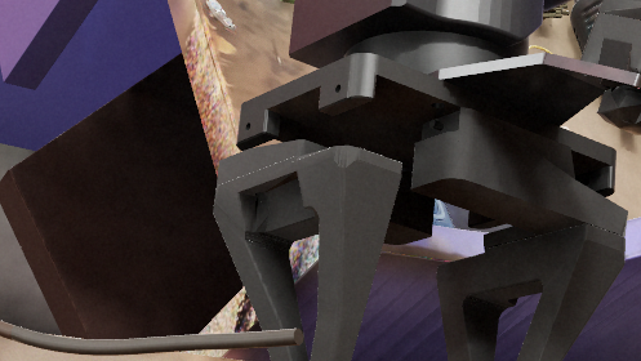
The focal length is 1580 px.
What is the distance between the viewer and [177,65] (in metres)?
0.807

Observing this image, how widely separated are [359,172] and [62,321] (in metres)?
0.274

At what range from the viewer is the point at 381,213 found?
429 mm

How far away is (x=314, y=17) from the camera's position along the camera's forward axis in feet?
1.593

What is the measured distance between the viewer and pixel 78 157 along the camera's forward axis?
0.716m

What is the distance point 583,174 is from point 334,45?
8.7 cm

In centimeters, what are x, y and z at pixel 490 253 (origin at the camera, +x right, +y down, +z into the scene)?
(5.4, 2.3, 50.1)

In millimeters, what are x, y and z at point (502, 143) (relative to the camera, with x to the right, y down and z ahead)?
(52, -11, 457)

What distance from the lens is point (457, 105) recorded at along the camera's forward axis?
45.0 centimetres

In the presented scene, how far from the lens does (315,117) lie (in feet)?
1.541

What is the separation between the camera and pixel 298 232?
1.498ft

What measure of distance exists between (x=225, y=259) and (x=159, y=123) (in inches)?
3.23

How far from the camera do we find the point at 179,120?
2.554 feet

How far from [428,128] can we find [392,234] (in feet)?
0.162

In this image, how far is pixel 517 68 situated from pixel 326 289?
3.15 inches

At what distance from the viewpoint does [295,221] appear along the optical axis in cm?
44.8

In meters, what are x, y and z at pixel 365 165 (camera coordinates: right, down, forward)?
(0.012, -0.004, 0.424)

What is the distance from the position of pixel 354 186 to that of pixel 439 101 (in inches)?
1.68
